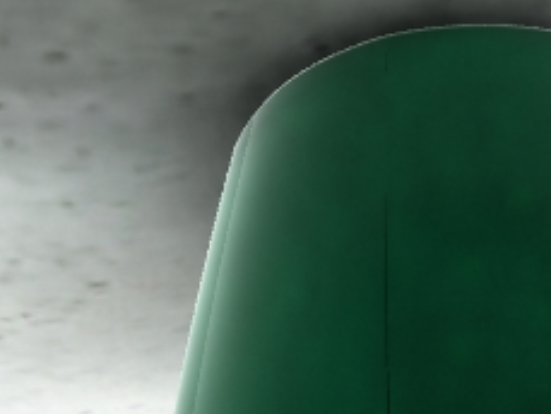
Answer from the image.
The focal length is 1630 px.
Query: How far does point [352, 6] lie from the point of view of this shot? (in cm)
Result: 16.6 cm.
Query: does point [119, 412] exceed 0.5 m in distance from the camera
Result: No.
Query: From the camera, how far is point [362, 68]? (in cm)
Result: 16.5 cm.
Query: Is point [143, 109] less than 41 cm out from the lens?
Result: Yes.
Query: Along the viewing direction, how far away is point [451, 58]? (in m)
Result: 0.162 m.
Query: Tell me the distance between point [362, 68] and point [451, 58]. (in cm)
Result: 0.9 cm.
